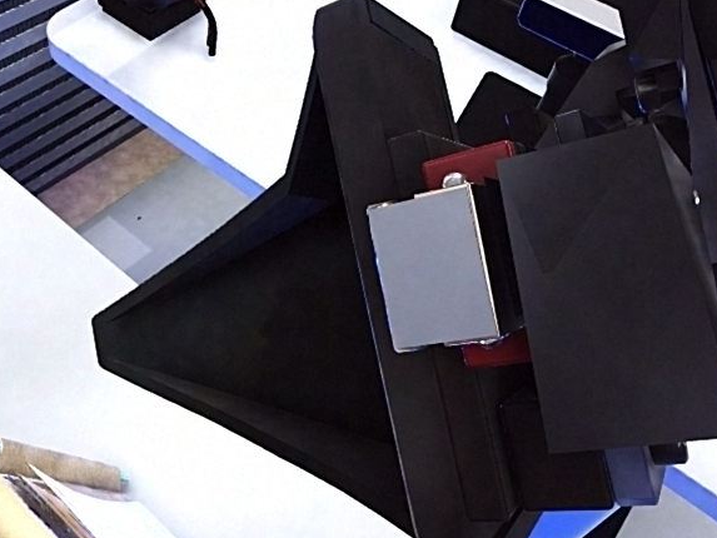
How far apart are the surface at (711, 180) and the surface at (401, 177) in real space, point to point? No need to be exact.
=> Around 4 cm, point to point.
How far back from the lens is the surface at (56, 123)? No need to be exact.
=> The depth is 131 cm.
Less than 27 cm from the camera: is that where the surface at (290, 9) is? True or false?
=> False
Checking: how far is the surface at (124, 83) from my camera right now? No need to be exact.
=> It's 53 cm away.
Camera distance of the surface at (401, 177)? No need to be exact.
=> Its depth is about 8 cm.
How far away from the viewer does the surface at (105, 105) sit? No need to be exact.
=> I'd estimate 138 cm.
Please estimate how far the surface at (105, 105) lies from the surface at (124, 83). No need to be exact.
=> Close to 93 cm.
